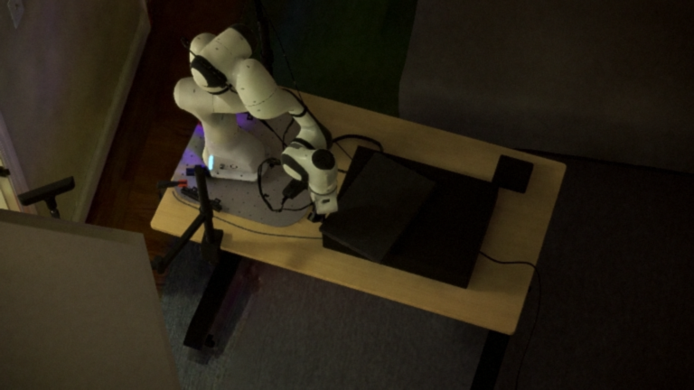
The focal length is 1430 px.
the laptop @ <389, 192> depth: 4.55 m
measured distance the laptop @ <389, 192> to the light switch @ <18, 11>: 1.32 m
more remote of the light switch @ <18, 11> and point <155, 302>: The light switch @ <18, 11>
